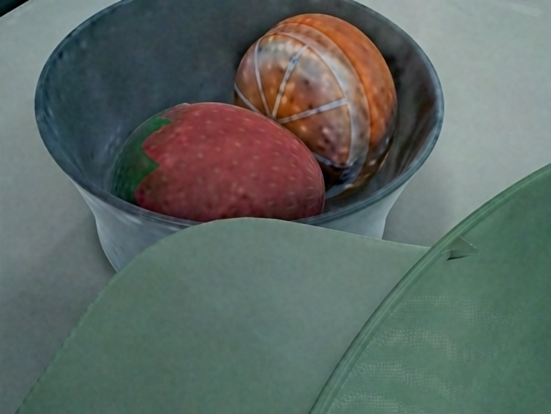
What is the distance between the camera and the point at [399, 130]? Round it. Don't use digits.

Eighteen centimetres.

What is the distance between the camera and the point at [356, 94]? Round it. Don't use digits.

Sixteen centimetres.

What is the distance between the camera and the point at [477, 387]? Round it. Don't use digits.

Eleven centimetres.

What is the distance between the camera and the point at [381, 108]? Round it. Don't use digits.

Seventeen centimetres.

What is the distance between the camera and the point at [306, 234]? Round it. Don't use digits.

Seven centimetres.

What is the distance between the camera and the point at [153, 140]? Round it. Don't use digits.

Sixteen centimetres.

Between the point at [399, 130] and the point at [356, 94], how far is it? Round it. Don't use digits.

Two centimetres.

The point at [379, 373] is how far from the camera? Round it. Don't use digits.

Seven centimetres.

